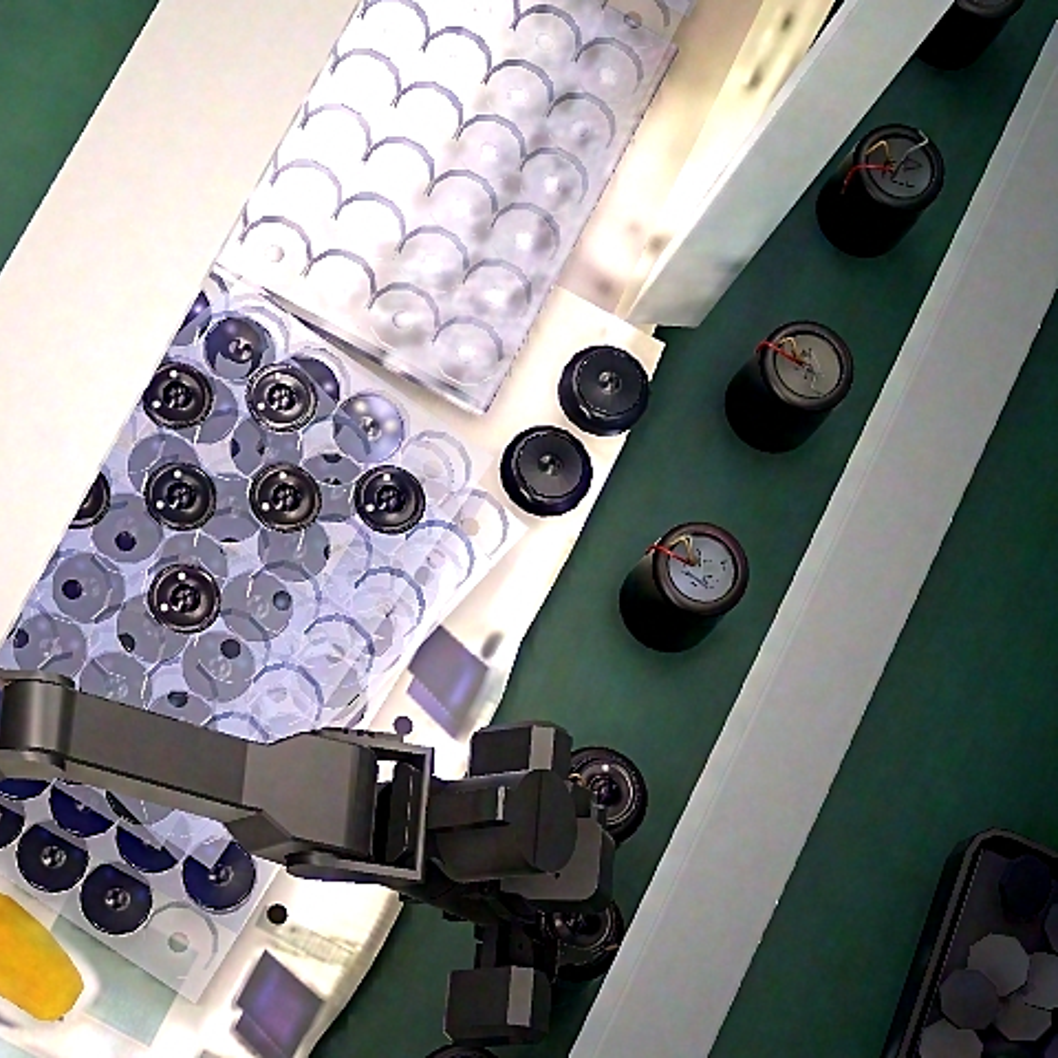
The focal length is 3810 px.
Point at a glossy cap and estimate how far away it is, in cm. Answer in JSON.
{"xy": [188, 402], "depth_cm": 235.9}
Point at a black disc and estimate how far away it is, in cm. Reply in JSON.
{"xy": [549, 486], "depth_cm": 242.4}
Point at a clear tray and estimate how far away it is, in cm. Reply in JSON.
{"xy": [73, 633], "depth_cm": 229.9}
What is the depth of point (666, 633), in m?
2.41
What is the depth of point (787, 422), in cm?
245.0
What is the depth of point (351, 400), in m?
2.39
